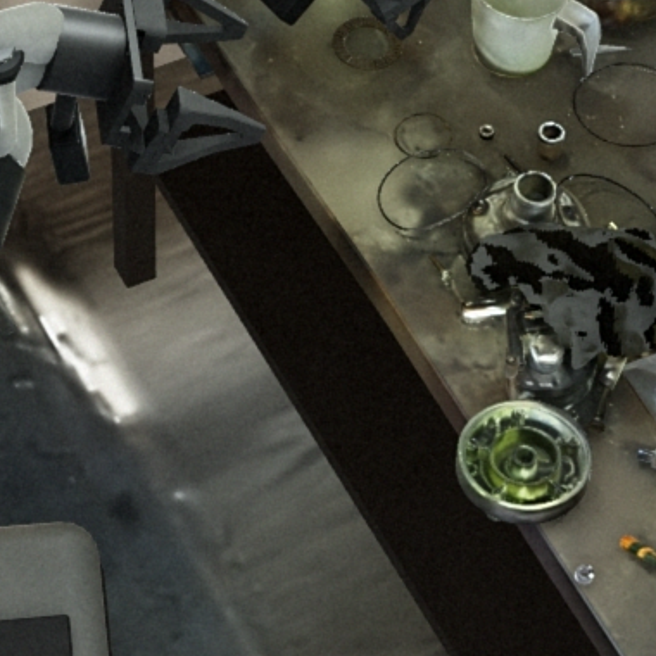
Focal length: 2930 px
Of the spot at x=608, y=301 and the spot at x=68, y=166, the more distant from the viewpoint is the spot at x=608, y=301.
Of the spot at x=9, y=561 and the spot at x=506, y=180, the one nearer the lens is the spot at x=506, y=180.
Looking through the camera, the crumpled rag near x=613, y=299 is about 8ft away.
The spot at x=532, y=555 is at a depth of 10ft.
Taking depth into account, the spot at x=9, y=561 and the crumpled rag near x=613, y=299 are 3ft apart.
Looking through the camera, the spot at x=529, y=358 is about 8ft away.
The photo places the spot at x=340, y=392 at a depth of 11ft.
